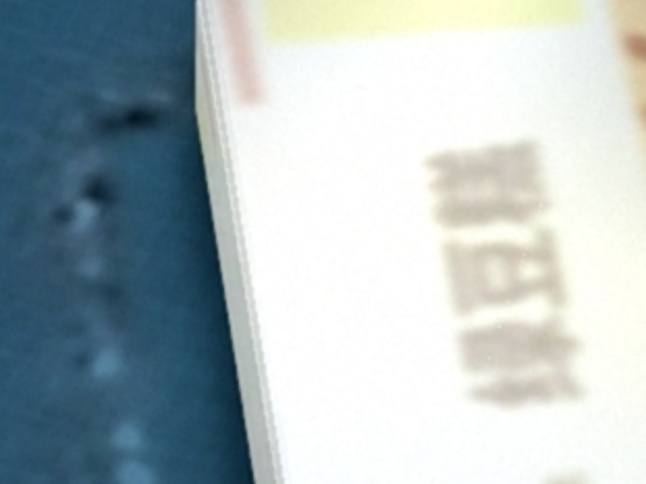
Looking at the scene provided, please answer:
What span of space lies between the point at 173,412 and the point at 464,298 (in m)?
0.041

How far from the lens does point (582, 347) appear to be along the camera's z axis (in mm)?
450

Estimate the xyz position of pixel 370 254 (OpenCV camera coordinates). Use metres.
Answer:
(0.005, 0.001, 0.458)

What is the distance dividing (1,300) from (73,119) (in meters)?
0.030

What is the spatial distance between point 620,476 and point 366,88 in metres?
0.062

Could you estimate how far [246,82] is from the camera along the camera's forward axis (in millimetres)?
474

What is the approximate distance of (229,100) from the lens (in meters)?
0.472

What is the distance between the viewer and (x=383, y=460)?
17.32 inches

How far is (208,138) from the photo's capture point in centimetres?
48.6

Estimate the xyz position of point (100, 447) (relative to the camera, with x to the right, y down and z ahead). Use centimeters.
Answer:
(-2.6, 2.4, 47.0)

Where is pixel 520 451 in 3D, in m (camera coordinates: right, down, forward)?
(0.021, 0.023, 0.441)

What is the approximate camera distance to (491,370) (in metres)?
0.448

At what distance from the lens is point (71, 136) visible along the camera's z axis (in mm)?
501

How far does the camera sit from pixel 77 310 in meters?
0.483

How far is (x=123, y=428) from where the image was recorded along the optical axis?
0.472 meters
